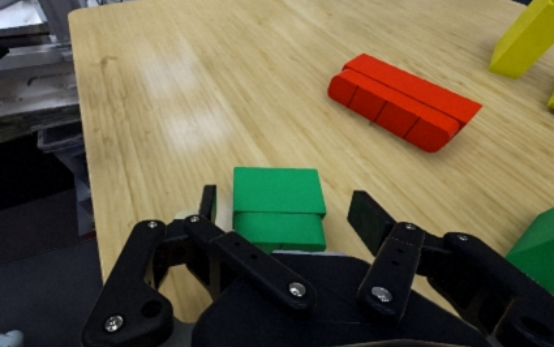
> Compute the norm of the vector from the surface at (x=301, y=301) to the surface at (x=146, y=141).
around 21.7 centimetres
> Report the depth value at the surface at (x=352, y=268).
around 9.8 centimetres
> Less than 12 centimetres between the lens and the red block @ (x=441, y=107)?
nope
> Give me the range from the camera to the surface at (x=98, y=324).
around 5.6 centimetres
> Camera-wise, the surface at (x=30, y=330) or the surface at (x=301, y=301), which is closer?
the surface at (x=301, y=301)
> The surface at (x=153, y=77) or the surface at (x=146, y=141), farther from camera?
the surface at (x=153, y=77)
